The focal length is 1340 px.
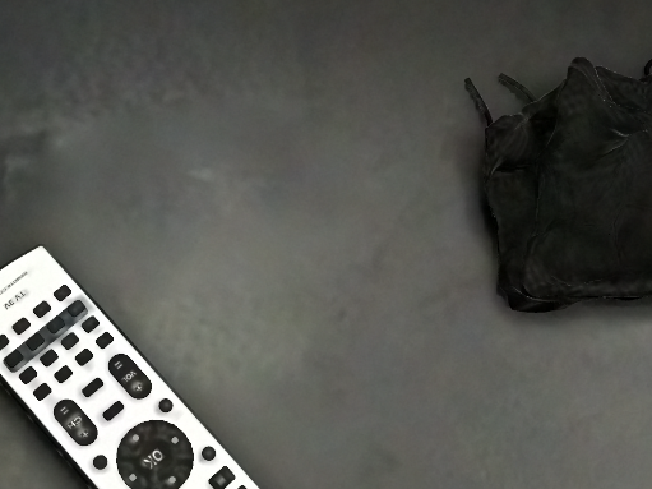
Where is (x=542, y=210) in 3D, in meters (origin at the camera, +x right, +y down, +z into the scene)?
(0.094, -0.015, 0.591)

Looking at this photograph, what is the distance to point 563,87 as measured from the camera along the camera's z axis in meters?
0.598

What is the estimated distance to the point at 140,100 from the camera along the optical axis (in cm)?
59.9

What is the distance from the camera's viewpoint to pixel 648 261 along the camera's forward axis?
0.581 metres

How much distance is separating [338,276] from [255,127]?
0.257 feet

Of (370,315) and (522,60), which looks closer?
(370,315)

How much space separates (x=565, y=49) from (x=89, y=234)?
24.1 cm

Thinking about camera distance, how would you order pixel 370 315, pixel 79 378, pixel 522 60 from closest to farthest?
pixel 79 378, pixel 370 315, pixel 522 60

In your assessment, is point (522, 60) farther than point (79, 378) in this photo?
Yes

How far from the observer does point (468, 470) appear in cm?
56.0

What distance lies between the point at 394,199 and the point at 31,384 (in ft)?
0.588

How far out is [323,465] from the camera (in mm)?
552

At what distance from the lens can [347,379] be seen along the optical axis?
56.6 centimetres

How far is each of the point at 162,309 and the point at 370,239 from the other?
9.6 centimetres

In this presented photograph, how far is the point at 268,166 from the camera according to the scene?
596mm

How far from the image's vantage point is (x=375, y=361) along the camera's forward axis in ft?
1.872

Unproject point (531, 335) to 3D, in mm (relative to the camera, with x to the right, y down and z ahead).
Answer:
(88, 38, 584)
